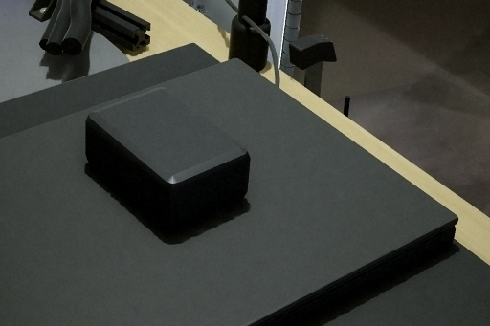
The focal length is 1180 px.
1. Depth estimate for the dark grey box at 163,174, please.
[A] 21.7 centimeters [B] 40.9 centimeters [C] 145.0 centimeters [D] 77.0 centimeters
D
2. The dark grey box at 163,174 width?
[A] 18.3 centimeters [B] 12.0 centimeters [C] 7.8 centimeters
C
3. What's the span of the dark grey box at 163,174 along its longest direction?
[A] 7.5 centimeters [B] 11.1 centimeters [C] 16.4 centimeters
B
